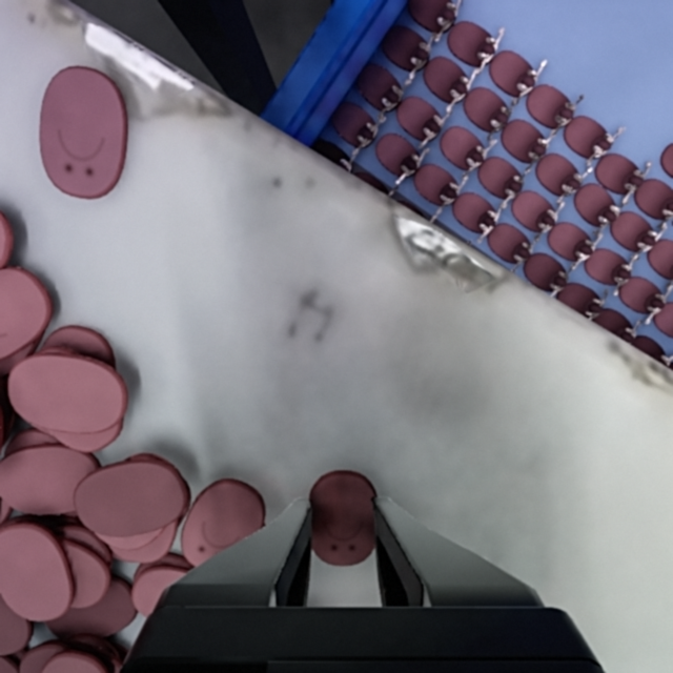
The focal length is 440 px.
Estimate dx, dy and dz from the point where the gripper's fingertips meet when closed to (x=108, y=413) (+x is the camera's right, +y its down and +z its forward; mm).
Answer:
(-70, -36, -16)

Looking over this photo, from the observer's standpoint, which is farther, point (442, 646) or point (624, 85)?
point (624, 85)

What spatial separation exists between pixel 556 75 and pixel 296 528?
35.9 cm

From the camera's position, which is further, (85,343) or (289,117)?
(289,117)

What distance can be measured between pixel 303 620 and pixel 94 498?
9.7cm

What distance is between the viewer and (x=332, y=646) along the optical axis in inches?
2.46

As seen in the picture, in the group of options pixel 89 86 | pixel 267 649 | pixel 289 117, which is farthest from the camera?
pixel 289 117

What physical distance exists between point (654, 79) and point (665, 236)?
0.11 m

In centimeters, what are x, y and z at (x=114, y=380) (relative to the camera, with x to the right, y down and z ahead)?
(-6.5, 1.3, 13.0)

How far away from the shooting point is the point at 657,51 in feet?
1.04

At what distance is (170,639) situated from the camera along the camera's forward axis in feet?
0.21

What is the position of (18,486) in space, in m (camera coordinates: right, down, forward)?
(-0.103, 0.048, 0.142)

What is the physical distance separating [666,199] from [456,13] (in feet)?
0.68

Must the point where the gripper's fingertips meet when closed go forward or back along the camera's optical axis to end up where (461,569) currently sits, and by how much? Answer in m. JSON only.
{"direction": "back", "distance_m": 0.065}

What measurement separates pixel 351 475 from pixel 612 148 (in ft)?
1.09

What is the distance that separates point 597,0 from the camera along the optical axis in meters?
0.31

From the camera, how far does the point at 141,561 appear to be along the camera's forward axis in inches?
5.68

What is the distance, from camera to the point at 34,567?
13.9cm

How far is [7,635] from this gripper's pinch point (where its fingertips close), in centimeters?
12.2

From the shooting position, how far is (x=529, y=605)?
0.07m

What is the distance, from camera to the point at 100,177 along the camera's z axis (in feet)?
0.41

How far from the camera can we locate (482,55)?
309mm

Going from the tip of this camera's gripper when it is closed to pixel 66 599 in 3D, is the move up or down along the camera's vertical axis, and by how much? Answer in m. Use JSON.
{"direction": "down", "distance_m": 0.025}

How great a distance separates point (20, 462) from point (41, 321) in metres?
0.05

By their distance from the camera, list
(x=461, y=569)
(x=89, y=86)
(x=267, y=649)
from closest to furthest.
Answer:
(x=267, y=649) < (x=461, y=569) < (x=89, y=86)

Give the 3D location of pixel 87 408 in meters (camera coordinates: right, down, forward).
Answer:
(-0.074, 0.021, 0.131)

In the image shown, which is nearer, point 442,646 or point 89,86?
point 442,646
